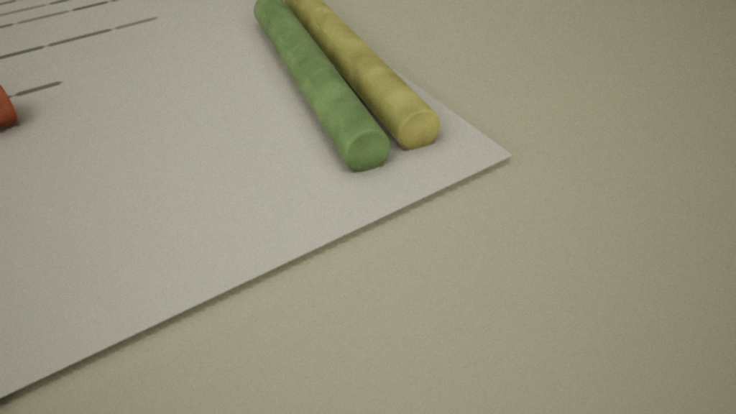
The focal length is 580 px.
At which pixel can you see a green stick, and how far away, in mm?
(361, 136), 109 mm

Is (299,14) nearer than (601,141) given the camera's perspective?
No

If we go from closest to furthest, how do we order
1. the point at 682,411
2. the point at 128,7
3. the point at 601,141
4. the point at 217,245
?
the point at 682,411
the point at 217,245
the point at 601,141
the point at 128,7

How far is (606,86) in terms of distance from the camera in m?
0.141

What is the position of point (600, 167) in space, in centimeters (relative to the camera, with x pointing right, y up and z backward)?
(4.6, 0.8, -11.6)

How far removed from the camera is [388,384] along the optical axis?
0.263ft

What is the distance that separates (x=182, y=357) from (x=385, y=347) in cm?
3.0

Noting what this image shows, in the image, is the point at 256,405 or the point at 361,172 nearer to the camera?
the point at 256,405

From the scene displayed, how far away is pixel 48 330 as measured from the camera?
3.42 inches

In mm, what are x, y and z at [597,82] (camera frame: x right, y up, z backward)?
(56, 30, -143)

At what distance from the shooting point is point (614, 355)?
82 millimetres

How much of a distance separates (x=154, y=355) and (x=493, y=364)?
0.161 feet

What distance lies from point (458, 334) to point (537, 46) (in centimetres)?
10.2

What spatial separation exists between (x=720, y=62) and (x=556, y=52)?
0.131 feet

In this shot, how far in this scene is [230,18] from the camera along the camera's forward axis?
17.8cm

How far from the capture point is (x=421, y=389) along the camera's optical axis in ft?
0.261

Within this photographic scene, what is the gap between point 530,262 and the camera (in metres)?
0.097

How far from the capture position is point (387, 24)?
0.573 ft
